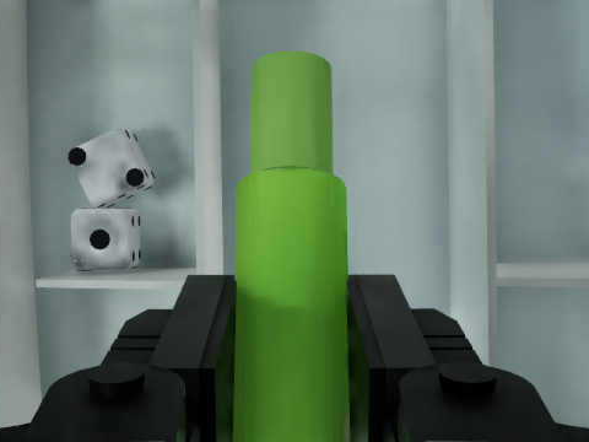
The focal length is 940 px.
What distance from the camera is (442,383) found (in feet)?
0.270

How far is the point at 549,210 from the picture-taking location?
0.686 feet

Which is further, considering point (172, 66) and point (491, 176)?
point (172, 66)

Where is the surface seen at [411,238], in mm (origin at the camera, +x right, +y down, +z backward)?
(26, 4, -209)

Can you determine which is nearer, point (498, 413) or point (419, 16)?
point (498, 413)

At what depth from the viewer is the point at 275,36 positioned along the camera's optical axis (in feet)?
0.686

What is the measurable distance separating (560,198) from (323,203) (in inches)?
4.17

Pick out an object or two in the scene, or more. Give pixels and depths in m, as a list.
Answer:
- green tube (301, 203): 0.117 m
- white die (107, 235): 0.197 m

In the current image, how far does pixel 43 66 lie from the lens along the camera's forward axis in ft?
0.688

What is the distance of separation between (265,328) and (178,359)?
22mm

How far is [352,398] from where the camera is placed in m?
0.110

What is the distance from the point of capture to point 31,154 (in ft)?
0.689

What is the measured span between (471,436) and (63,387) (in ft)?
0.117

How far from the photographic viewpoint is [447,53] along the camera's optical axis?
8.21 inches

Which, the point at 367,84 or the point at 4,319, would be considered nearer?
the point at 4,319

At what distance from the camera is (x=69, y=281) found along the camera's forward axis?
6.98 inches

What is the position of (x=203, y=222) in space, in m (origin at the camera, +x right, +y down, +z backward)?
(-0.017, 0.000, -0.170)

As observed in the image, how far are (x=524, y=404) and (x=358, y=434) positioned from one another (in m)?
0.027
